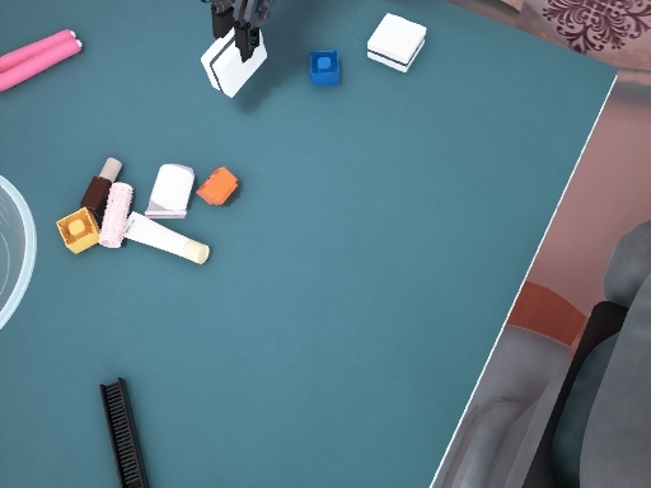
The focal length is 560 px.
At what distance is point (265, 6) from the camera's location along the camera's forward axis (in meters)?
0.486

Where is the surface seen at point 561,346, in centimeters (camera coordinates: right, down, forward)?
(42.0, 18.2, 100.0)

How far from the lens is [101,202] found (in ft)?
1.903

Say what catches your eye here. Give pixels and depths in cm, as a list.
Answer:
- yellow building block (84,235): 56.7 cm
- white cream tube (140,233): 57.0 cm
- brown nail polish bottle (95,197): 57.8 cm
- white sponge (224,69): 51.9 cm
- pink foam hair curler (36,55): 66.6 cm
- black ribbed bar (131,450): 49.1 cm

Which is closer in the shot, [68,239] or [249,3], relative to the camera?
[249,3]

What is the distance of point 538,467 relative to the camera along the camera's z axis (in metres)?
0.344

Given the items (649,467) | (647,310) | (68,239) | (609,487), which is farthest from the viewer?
(68,239)

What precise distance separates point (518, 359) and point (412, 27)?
1.993 feet

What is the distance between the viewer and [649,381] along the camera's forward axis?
20.1 centimetres

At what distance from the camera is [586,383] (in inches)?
12.90

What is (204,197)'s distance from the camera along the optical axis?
1.906 ft

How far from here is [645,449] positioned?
7.26 inches

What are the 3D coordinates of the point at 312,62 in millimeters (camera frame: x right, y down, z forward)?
(-15, -206, 637)

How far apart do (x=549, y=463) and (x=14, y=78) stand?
0.670m

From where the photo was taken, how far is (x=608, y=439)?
221mm

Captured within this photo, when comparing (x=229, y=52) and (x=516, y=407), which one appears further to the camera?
(x=516, y=407)

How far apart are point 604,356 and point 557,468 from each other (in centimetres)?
7.0

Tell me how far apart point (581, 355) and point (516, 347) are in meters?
0.650
